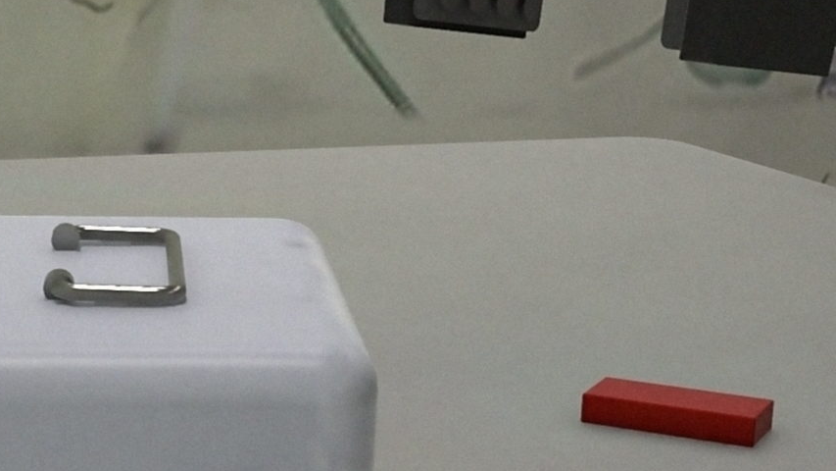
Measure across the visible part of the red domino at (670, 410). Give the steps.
True span ≈ 4.5 cm
Edge pixels: (582, 398), (772, 425)
Span in the image = √((772 - 582)² + (425 - 398)²) = 192 px
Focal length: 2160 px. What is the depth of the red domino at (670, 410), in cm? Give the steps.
Distance from the camera = focal length · true span / span in the image = 2160 · 4.5 / 192 = 50.6 cm
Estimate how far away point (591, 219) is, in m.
0.784
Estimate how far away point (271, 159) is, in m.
0.901
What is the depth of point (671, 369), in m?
0.579
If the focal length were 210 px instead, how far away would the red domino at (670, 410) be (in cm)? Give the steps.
Distance from the camera = focal length · true span / span in the image = 210 · 4.5 / 192 = 4.9 cm
